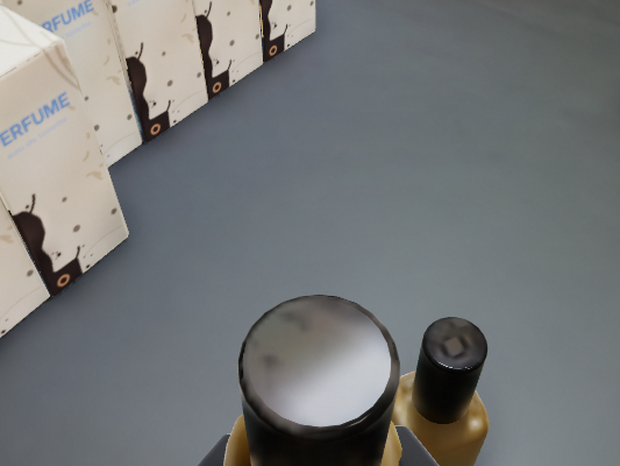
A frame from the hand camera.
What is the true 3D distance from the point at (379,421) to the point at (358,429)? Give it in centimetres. Looks like 0.3 centimetres.
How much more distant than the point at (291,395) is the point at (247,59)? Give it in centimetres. I'd say 26.5 centimetres.
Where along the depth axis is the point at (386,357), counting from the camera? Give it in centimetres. Around 6.7 centimetres.
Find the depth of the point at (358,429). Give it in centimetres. Around 6.3 centimetres.
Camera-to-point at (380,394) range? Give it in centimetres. About 6.5 centimetres.
